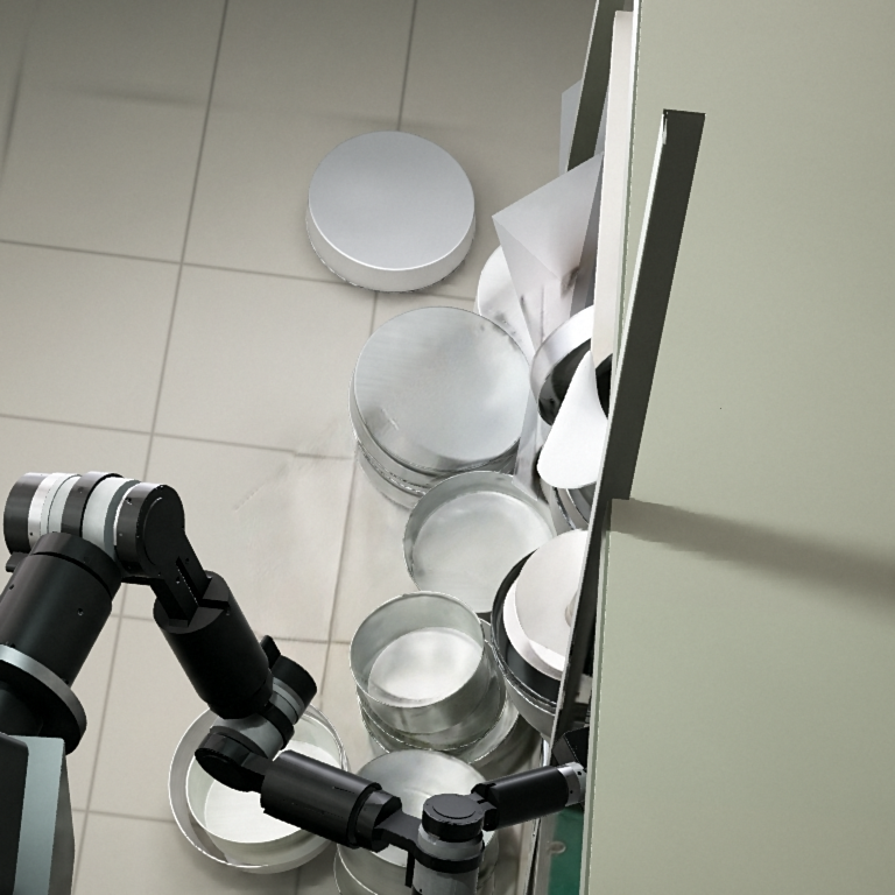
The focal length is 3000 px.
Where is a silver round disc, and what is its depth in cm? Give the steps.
Position in the image: (397, 230)
Edges: (306, 212), (474, 212)
Apparent size = 474 − 306 = 168 px
True size ≈ 25.9 cm
Distance from the camera = focal length × true size / apparent size = 3000 × 25.9 / 168 = 462.5 cm
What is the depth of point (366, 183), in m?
4.656
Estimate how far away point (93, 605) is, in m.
2.889
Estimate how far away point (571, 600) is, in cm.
336.4
